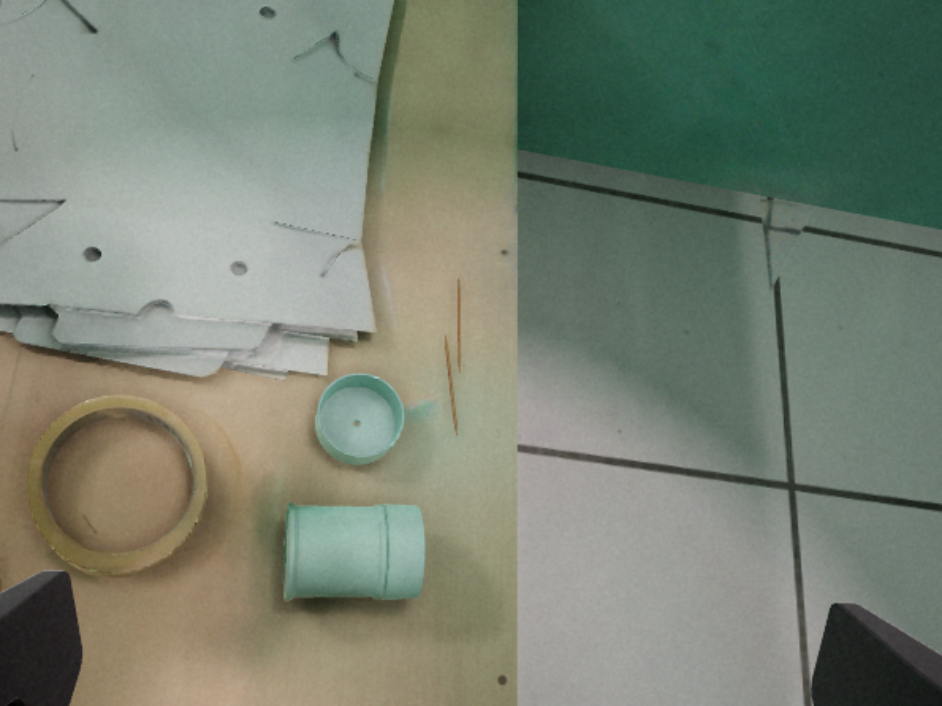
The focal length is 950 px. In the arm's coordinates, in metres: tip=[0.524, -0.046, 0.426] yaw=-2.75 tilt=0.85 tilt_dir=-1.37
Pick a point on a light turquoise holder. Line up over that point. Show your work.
Light turquoise holder: at (387, 557)
Going straight down, the gripper lands at: (268, 697)
Error right in the image ≈ 0.048 m
Error up in the image ≈ 0.067 m
Image right, in the arm's axes = (cos(yaw), sin(yaw)) = (cos(-2.75), sin(-2.75)) = (-0.924, -0.382)
Image up, in the arm's axes = (-sin(yaw), cos(yaw)) = (0.382, -0.924)
Move = error right × image right + error up × image up = 0.048 × (-0.924, -0.382) + 0.067 × (0.382, -0.924) = (-0.019, -0.080) m
New position = tip + move = (0.524, -0.046) + (-0.019, -0.080) = (0.505, -0.126) m
Length of the move = √((-0.019)² + (-0.080)²) = 0.082 m
Lined up before moving (within 0.02 m)? 0.082 ≥ 0.02, so no
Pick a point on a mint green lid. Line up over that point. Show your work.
Mint green lid: at (358, 447)
Going straight down, the gripper lands at: (268, 697)
Error right in the image ≈ 0.035 m
Error up in the image ≈ 0.135 m
Image right, in the arm's axes = (cos(yaw), sin(yaw)) = (cos(-2.75), sin(-2.75)) = (-0.924, -0.382)
Image up, in the arm's axes = (-sin(yaw), cos(yaw)) = (0.382, -0.924)
Move = error right × image right + error up × image up = 0.035 × (-0.924, -0.382) + 0.135 × (0.382, -0.924) = (0.019, -0.138) m
New position = tip + move = (0.524, -0.046) + (0.019, -0.138) = (0.543, -0.184) m
Length of the move = √(0.019² + (-0.138)²) = 0.139 m
Lined up before moving (within 0.02 m)? 0.139 ≥ 0.02, so no
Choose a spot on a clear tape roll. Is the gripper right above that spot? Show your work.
Clear tape roll: at (102, 567)
Going straight down, the gripper lands at: (268, 697)
Error right in the image ≈ -0.089 m
Error up in the image ≈ 0.056 m
Image right, in the arm's axes = (cos(yaw), sin(yaw)) = (cos(-2.75), sin(-2.75)) = (-0.924, -0.382)
Image up, in the arm's axes = (-sin(yaw), cos(yaw)) = (0.382, -0.924)
Move = error right × image right + error up × image up = -0.089 × (-0.924, -0.382) + 0.056 × (0.382, -0.924) = (0.104, -0.018) m
New position = tip + move = (0.524, -0.046) + (0.104, -0.018) = (0.628, -0.064) m
Length of the move = √(0.104² + (-0.018)²) = 0.106 m
Lined up (within 0.02 m)? 0.106 ≥ 0.02, so no
